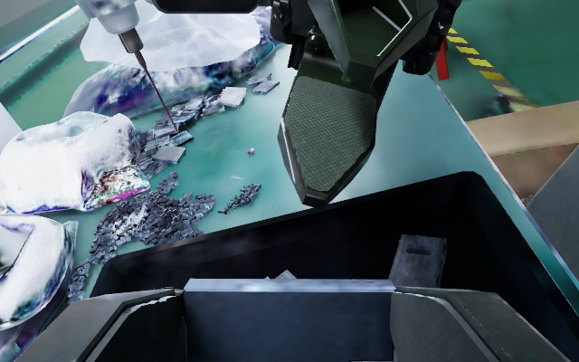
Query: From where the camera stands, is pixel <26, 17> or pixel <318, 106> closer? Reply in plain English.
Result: Closer: pixel <318, 106>
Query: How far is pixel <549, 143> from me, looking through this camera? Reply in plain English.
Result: Depth: 93 cm.
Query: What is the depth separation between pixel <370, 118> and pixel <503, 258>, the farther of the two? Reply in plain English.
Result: Approximately 3 cm.
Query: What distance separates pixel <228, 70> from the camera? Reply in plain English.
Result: The depth is 41 cm.
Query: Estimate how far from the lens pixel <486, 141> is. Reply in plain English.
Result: The depth is 97 cm.
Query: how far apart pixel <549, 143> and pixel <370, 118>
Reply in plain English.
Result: About 96 cm, straight-line.
